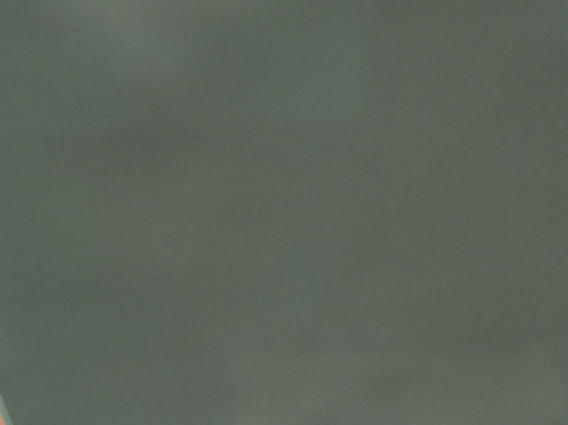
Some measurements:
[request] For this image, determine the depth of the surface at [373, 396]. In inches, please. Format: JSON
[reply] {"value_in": 2.4}
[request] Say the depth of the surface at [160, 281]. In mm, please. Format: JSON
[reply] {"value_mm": 54}
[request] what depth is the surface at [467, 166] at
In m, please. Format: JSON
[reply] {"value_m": 0.047}
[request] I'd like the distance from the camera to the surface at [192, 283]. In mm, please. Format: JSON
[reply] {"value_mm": 54}
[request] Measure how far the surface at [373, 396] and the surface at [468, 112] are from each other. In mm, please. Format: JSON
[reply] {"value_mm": 23}
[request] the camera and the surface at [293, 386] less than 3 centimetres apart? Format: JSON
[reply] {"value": false}
